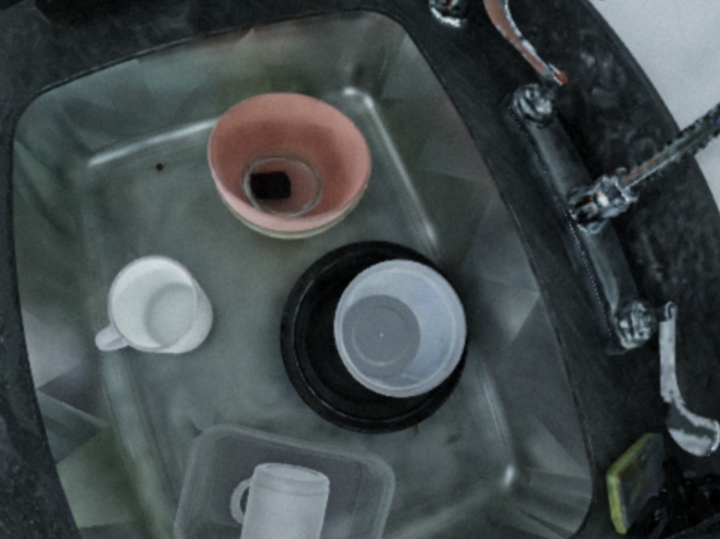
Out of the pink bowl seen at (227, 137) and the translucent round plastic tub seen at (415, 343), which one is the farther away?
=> The translucent round plastic tub is further.
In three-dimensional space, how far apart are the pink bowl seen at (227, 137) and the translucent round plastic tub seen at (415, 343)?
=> Just about 280 mm.
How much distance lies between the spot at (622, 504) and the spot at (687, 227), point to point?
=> Around 230 mm, point to point.
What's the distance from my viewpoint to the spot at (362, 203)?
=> Roughly 445 mm.
